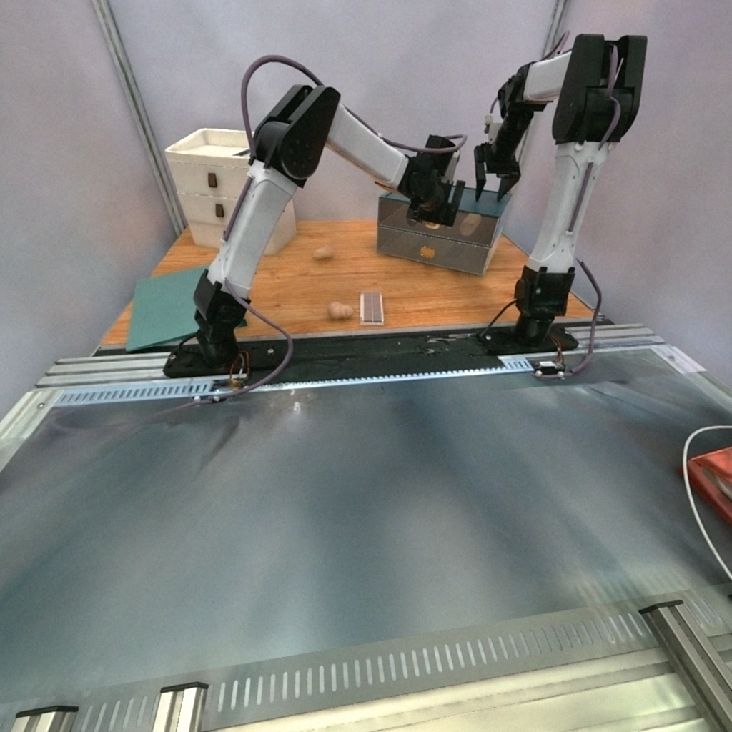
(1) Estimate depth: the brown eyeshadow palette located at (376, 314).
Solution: 73.4cm or so.
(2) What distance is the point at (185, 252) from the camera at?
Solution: Somewhere near 98.1cm.
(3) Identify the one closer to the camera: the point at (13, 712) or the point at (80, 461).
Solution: The point at (13, 712).
